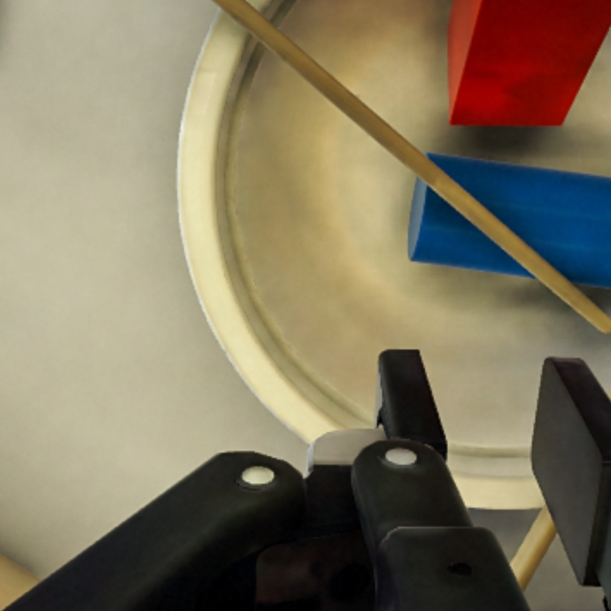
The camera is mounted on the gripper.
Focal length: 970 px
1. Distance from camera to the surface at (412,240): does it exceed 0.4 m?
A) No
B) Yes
A) No
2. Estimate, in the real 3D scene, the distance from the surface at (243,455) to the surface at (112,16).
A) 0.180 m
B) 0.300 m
A) 0.180 m
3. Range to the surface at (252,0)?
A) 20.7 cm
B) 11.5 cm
A) 20.7 cm
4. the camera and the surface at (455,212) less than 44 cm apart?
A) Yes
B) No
A) Yes
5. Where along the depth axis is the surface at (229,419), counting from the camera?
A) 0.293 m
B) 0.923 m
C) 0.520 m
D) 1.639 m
A) 0.293 m
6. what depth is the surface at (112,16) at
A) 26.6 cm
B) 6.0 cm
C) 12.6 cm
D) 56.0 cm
A) 26.6 cm
